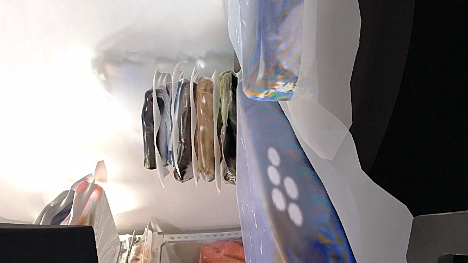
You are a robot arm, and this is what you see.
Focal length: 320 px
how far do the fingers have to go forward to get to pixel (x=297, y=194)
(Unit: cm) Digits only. 6.9
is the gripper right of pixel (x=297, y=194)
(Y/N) N
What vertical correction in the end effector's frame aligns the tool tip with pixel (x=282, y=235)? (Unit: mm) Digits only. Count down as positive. 19
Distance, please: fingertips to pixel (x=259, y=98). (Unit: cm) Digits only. 13.8
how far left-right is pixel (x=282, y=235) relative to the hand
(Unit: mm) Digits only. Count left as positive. -16
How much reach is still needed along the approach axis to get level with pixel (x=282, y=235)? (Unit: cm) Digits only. 5.1
